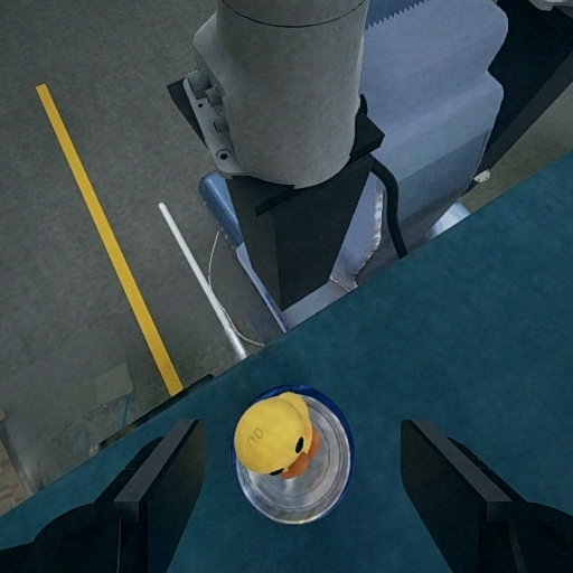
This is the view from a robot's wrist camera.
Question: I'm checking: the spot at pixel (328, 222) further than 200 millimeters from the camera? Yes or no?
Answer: Yes

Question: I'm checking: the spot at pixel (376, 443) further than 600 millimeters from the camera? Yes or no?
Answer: No

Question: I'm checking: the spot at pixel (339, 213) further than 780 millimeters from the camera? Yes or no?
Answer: No

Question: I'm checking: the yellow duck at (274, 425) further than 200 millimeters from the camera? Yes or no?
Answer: No

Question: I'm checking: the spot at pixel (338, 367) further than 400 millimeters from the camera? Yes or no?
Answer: No

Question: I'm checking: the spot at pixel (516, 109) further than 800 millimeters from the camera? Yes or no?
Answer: No

